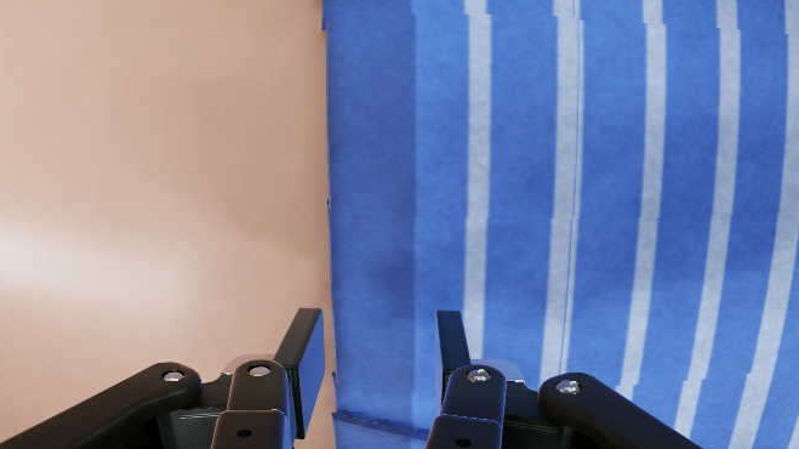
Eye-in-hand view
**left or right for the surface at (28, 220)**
Left.

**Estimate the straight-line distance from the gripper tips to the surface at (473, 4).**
Around 10.0 centimeters.

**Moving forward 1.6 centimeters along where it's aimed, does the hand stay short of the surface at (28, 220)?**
Yes.

